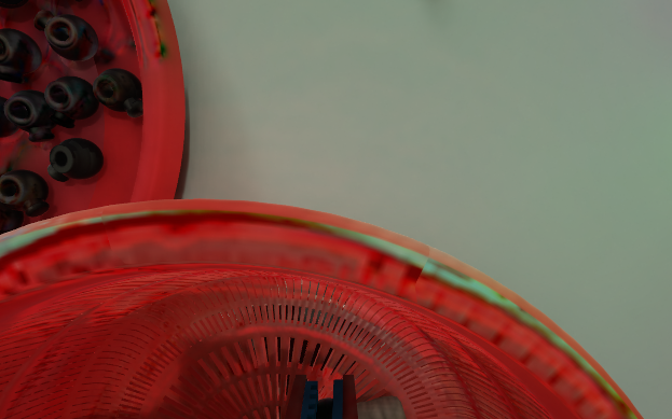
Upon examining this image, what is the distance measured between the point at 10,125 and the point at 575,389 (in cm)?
20.7

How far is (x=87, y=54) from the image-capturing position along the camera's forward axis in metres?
0.15

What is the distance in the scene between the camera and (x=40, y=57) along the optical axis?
154mm

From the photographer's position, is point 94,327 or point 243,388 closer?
point 94,327

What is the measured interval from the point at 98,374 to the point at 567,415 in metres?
0.17

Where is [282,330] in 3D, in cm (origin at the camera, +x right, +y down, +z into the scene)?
(-2.3, 5.2, 16.5)

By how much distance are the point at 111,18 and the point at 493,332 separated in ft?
0.58

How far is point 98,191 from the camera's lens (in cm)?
16.5

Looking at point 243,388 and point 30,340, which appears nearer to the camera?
point 30,340

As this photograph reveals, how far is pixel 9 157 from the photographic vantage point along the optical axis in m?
0.16

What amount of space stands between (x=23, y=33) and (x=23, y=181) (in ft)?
0.18

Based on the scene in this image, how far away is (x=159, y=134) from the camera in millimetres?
134

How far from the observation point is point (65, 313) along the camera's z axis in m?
0.12

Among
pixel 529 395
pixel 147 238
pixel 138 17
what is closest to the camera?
pixel 147 238

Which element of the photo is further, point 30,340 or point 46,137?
point 46,137

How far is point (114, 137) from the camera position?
0.532ft

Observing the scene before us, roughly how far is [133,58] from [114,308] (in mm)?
98

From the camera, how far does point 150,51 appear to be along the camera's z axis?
0.428ft

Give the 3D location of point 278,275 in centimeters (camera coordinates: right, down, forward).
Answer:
(-2.2, 2.5, 14.7)

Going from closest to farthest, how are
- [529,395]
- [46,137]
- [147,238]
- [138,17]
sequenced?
1. [147,238]
2. [529,395]
3. [138,17]
4. [46,137]

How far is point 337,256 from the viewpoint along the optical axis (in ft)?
0.25

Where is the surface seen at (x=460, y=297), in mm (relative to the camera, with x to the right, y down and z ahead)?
(26, 19, 79)
